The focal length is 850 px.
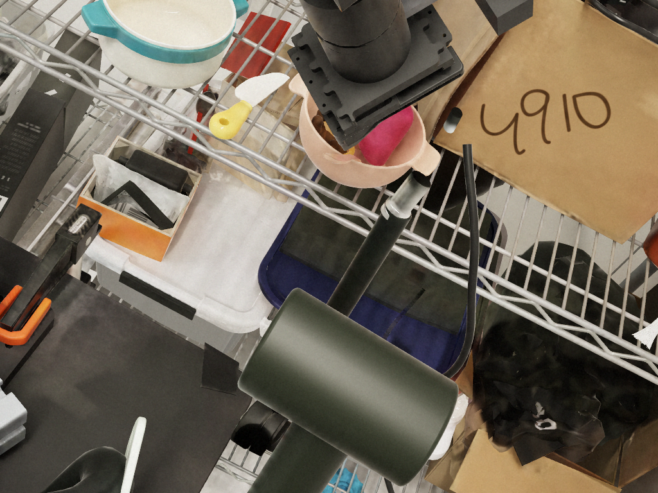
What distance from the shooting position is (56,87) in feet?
4.54

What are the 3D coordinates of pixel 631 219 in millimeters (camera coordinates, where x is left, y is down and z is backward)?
(-303, -27, -849)

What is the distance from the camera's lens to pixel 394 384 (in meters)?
0.25

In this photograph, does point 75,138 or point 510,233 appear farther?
point 510,233

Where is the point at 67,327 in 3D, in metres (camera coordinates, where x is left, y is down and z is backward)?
(0.180, 0.056, -0.584)

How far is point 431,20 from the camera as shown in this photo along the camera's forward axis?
1.867ft

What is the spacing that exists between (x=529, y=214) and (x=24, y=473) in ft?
5.29

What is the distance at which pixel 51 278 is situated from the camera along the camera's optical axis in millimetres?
570

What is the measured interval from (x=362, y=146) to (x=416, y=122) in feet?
0.19

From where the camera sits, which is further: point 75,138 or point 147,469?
point 75,138

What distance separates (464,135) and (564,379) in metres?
0.48

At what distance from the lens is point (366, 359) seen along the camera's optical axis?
0.821 feet

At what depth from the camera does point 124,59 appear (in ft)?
2.53

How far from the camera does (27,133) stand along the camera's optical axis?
4.290 feet

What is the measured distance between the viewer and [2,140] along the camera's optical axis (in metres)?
1.29

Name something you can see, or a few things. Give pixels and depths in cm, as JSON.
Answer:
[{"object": "toy knife", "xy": [233, 121], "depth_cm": 77.8}]

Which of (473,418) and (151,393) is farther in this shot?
(473,418)

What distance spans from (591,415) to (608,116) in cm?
50.9
